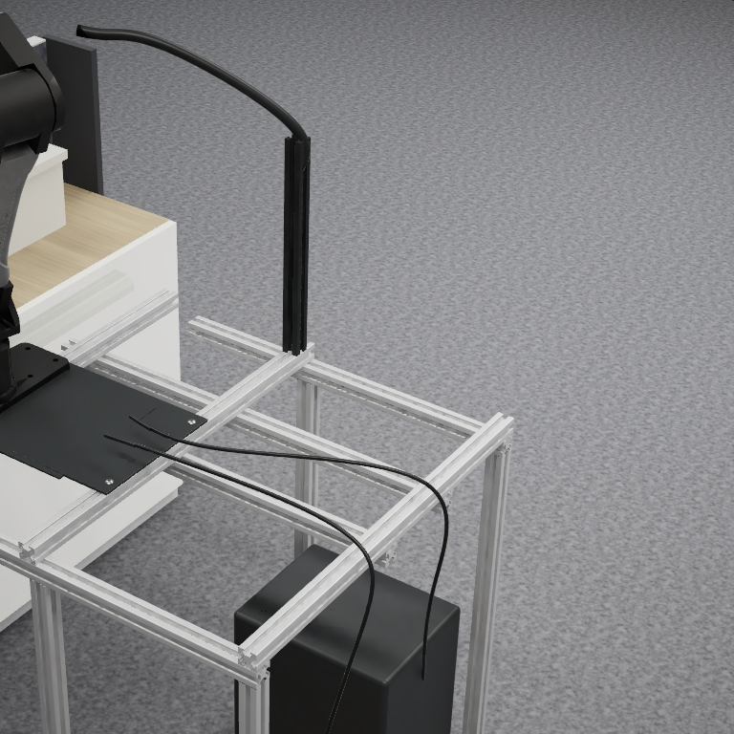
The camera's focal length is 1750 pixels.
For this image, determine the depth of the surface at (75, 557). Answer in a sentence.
The depth is 2.51 meters.
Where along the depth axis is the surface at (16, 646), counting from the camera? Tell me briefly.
Maybe 2.41 meters.
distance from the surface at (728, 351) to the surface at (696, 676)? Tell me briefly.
About 0.90 meters, straight-line.
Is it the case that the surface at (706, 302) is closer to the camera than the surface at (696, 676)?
nope
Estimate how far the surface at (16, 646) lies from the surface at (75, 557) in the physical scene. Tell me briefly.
roughly 0.16 meters
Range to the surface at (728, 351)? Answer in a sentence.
The surface at (728, 351) sits about 3.15 meters away.
